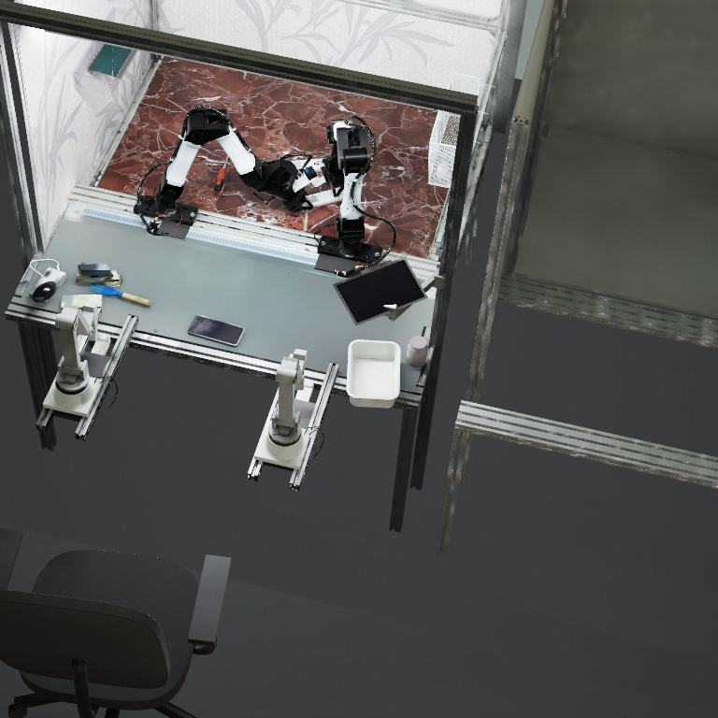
How much distance separates the camera from the white plastic tub near column 367, row 360? I need it in centimetres. A rough figure will do.
Answer: 450 centimeters
what is distance of the mesh basket near column 439, row 133 to the camera
I need it in centimetres. A rough figure will do.
Answer: 479 centimeters
How far is the dark rectangular block near column 100, row 270 from where the picture was taken? I need it in centimetres. A rough figure will do.
Answer: 459 centimeters
What's the camera's distance to the phone near column 217, row 326? I need it in centimetres. A rough figure will do.
Answer: 455 centimeters
Where along the depth axis is the clear basket near column 92, row 84, counting from the camera? I need it in centimetres. A rough figure will do.
Answer: 467 centimeters
How far off is the jar near column 419, row 359 from whoever took this picture? I need it in centimetres. A rough figure will do.
Answer: 446 centimeters
Camera distance of the spot at pixel column 667, row 175? I need it in centimetres. A rough figure will do.
Answer: 507 centimeters
